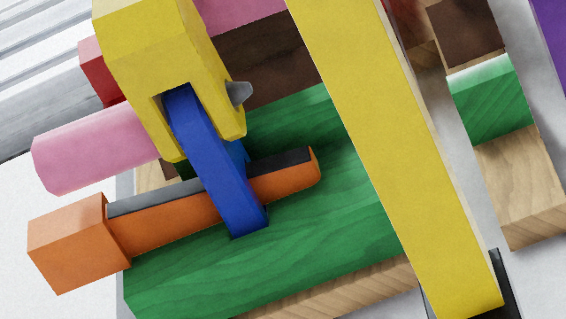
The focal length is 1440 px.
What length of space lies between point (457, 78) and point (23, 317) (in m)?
0.25

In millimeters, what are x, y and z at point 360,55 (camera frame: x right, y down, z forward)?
(12, -16, 219)

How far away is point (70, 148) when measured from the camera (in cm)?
37.4

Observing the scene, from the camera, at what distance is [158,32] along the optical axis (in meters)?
0.35

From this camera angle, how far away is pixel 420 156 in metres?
0.23

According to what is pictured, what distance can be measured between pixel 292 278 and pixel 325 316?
0.01 m

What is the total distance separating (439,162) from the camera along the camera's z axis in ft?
0.77

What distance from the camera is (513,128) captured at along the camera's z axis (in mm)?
407

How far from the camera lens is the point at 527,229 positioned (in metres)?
0.38

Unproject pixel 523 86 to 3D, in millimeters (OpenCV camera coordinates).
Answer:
(73, -22, 437)

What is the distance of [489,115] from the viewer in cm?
40.4

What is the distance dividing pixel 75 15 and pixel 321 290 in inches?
14.41

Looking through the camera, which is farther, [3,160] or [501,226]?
[3,160]

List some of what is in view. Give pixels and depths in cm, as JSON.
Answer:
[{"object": "yellow bracket", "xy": [145, 56], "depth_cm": 35.3}, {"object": "orange tapered bar", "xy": [104, 245], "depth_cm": 39.1}, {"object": "pink cylinder", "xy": [59, 171], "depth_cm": 37.5}]

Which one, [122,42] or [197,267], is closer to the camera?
[122,42]

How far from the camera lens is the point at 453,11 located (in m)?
0.44

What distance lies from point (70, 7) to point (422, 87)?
31.7 cm

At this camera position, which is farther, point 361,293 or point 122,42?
point 361,293
